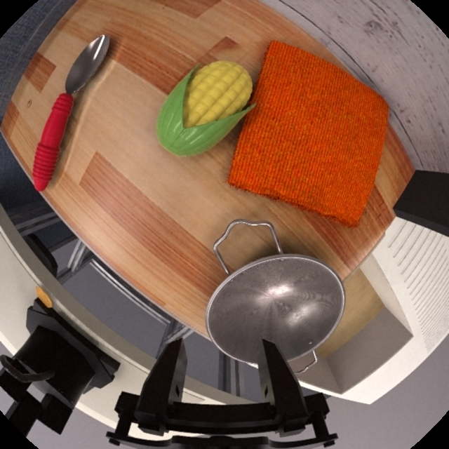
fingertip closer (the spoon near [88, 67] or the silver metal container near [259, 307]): the silver metal container
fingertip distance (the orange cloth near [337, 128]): 0.163 metres
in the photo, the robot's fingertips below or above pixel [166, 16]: below
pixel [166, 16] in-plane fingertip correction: left by 0.045 metres, then up by 0.238 metres
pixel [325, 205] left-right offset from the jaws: right by 0.068 metres
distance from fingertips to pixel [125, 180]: 0.134 metres
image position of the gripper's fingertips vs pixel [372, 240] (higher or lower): lower
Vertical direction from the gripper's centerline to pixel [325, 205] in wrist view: up
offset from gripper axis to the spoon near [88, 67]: left by 0.111 metres, then up by 0.199 metres
